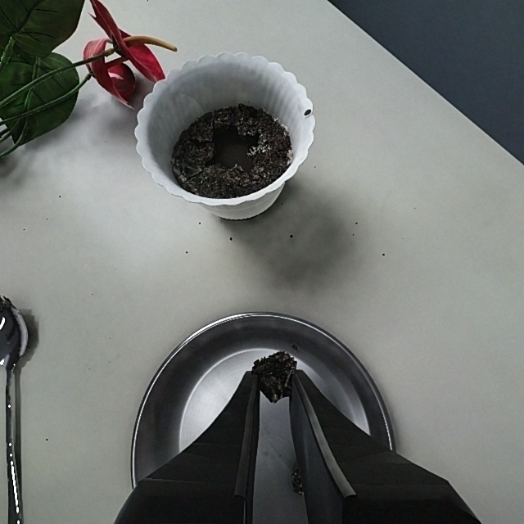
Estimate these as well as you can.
Sideways and up-down adjustment to point the claw at the artificial anthurium plant at <28, 68>? Answer: left 0.250 m; up 0.246 m
The gripper needs to line up with the white pot at <191, 95>; what side-to-side move does that take? Answer: left 0.062 m
Along the approach axis, how far is the artificial anthurium plant at <28, 68> ahead of the jaws? Answer: 0.158 m
